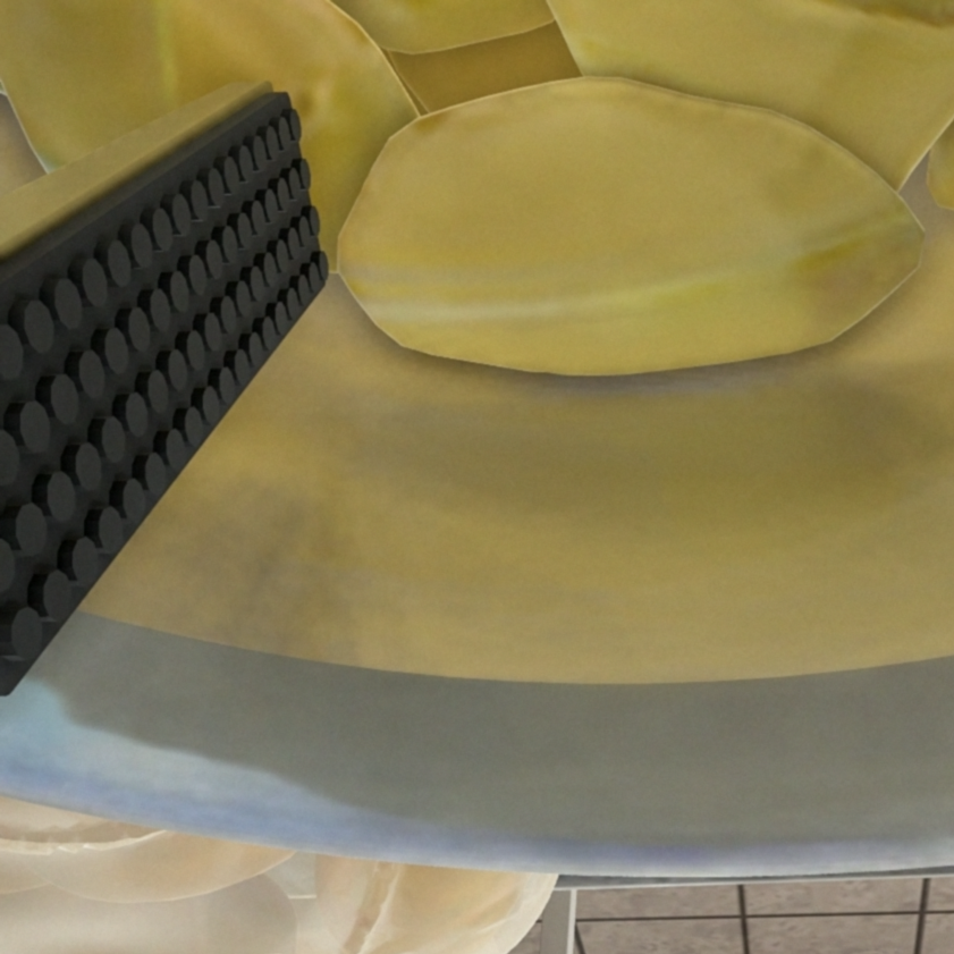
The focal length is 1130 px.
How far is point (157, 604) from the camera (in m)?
0.116
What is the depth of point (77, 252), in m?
0.075
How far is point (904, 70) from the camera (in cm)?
12.1
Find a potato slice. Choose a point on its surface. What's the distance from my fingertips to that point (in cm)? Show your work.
Where the fingertips would meet: pixel (690, 146), depth ≈ 12.4 cm
Potato slice: pixel (540, 185), depth ≈ 13.0 cm
Ahead = object depth - fingertip depth = 13.0 - 12.4 = 0.6 cm
Right of the fingertips ≈ -1.7 cm
Down from the fingertips ≈ 0.2 cm
Total distance = √(ahead² + right² + down²) = √(0.6² + (-1.7)² + 0.2²) = 1.8 cm
